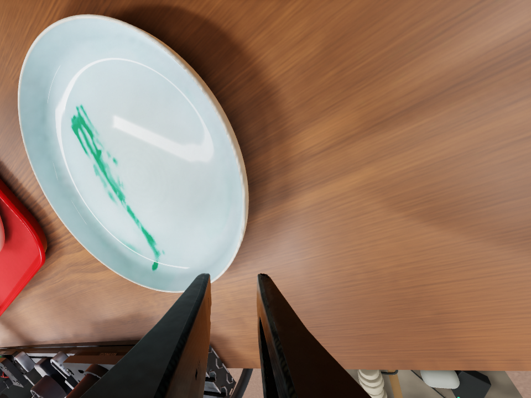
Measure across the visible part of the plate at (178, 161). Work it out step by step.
Real span: about 18.2 cm
Edge pixels: (49, 26), (217, 278)
Span in the image = sqrt((217 - 49)^2 + (278 - 26)^2) = 303 px
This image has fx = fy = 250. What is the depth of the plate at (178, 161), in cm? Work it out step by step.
Distance = focal length * real span / span in the image = 250 * 18.2 / 303 = 15.0 cm
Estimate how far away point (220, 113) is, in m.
0.117
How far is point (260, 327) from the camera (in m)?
0.085
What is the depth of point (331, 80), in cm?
11.3
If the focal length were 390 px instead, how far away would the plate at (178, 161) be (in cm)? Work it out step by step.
Distance = focal length * real span / span in the image = 390 * 18.2 / 303 = 23.4 cm
